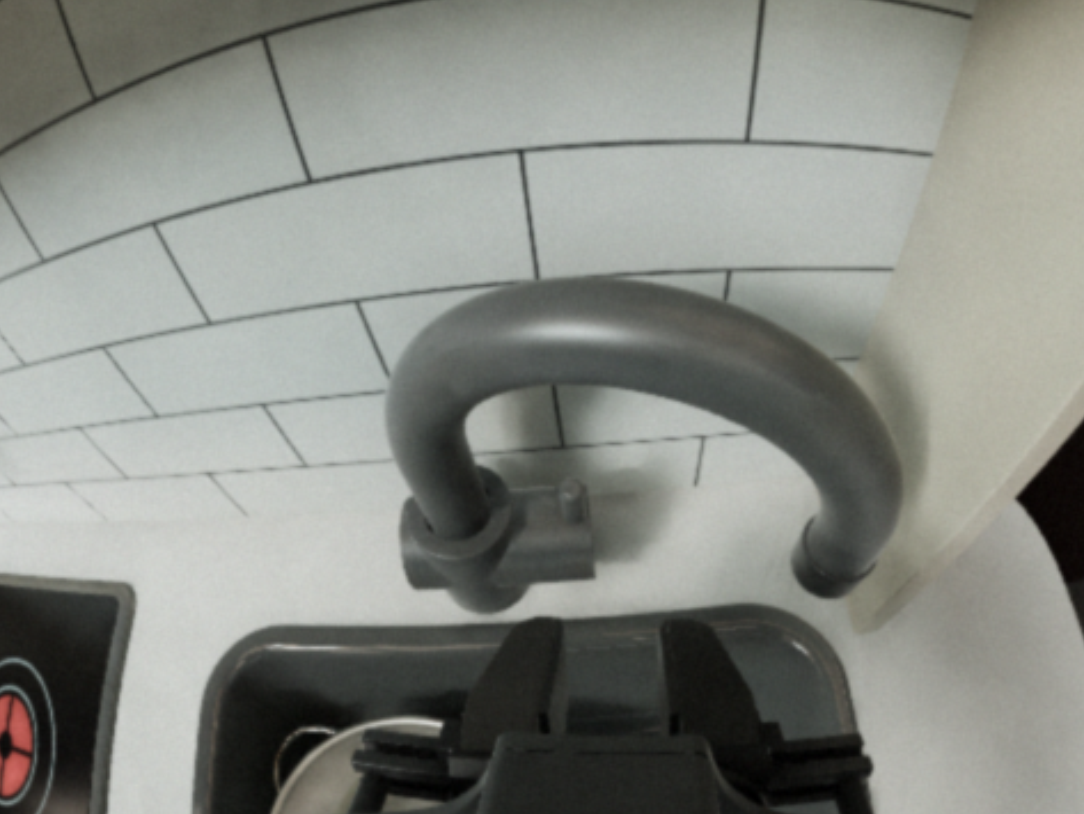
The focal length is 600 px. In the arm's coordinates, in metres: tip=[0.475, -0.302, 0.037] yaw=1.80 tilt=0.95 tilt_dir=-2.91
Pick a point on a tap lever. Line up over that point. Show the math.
Tap lever: at (576, 551)
Going straight down, the gripper lands at: (623, 719)
Offset right in the image ~ -0.013 m
Offset up in the image ~ 0.038 m
Image right, in the arm's axes = (cos(yaw), sin(yaw)) = (cos(1.80), sin(1.80)) = (-0.227, 0.974)
Image up, in the arm's axes = (-sin(yaw), cos(yaw)) = (-0.974, -0.227)
Move = offset right * image right + offset up * image up = -0.013 * (-0.227, 0.974) + 0.038 * (-0.974, -0.227) = (-0.034, -0.021) m
Target = tip + move = (0.475, -0.302) + (-0.034, -0.021) = (0.441, -0.323) m
Length of the move = sqrt((-0.034)**2 + (-0.021)**2) = 0.040 m
Already lined up (within 0.02 m)? 0.040 >= 0.02, so no
